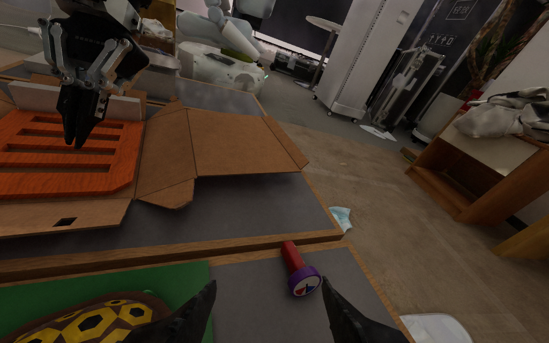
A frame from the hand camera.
> Relative to the hand, does the red rectangular handle at pixel 287,252 fall on the left or right? Tell me briefly.
Should be right.
> left or right of the gripper, pixel 41,123? Tell me briefly.
Pixel 41,123? left.
> Are the gripper fingertips closer than 50cm to the box at pixel 214,147?
yes
> Is it pixel 67,12 or the purple disc that's closer to the gripper fingers? Answer in a sentence.
The purple disc, it's closer.
> left/right + up/down from the tool axis to the long white bar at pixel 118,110
Answer in a sentence.
Jog 29.3cm to the left and 15.2cm up.
> How far to go forward till I'm level with the red rectangular handle at pixel 287,252? Tell me briefly.
Roughly 16.3cm.
